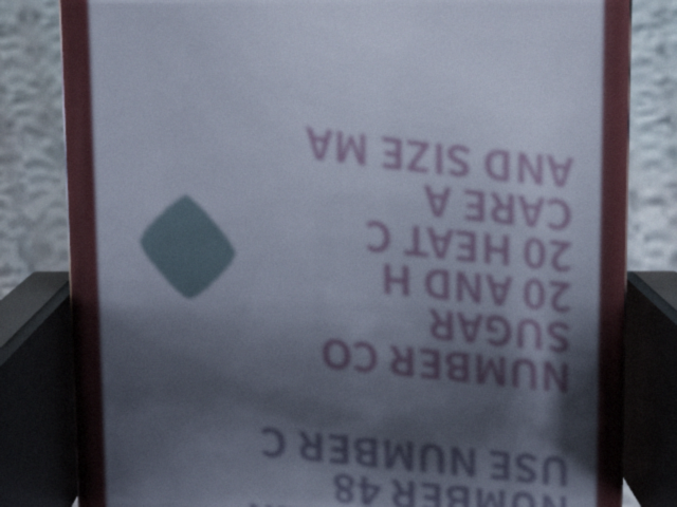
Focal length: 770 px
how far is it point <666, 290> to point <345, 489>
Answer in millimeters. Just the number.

41

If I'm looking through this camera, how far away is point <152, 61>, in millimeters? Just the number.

79

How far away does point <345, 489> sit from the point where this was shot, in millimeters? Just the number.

83

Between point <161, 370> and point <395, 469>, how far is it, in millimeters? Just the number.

27

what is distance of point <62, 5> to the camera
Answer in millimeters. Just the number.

79

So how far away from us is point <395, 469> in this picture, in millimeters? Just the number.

83

